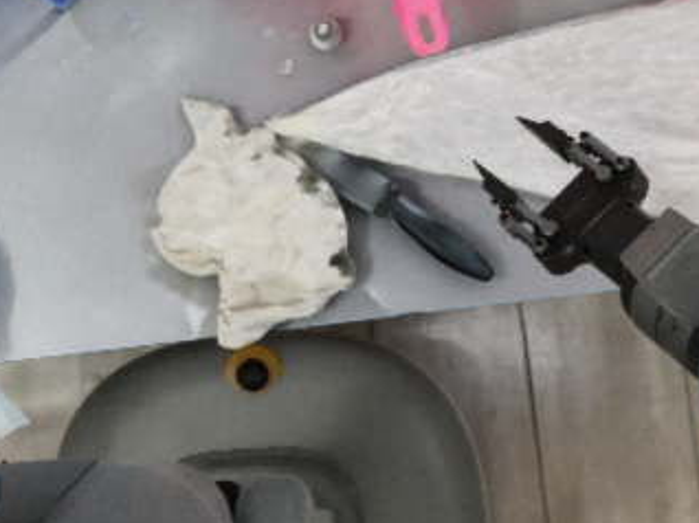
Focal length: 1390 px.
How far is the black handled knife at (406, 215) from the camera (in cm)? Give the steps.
True span: about 20.2 cm
Endpoints: (288, 136), (494, 274)
Apparent span = sqrt((494 - 288)^2 + (274 - 136)^2) = 248 px
Depth = focal length * true span / apparent span = 1390 * 20.2 / 248 = 113.2 cm
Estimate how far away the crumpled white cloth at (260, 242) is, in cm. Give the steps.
True span: about 16.9 cm
Endpoints: (194, 143), (308, 315)
Apparent span = sqrt((308 - 194)^2 + (315 - 143)^2) = 206 px
Depth = focal length * true span / apparent span = 1390 * 16.9 / 206 = 114.0 cm
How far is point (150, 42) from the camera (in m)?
1.18
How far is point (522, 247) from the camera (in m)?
1.12
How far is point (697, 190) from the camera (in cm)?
108.6
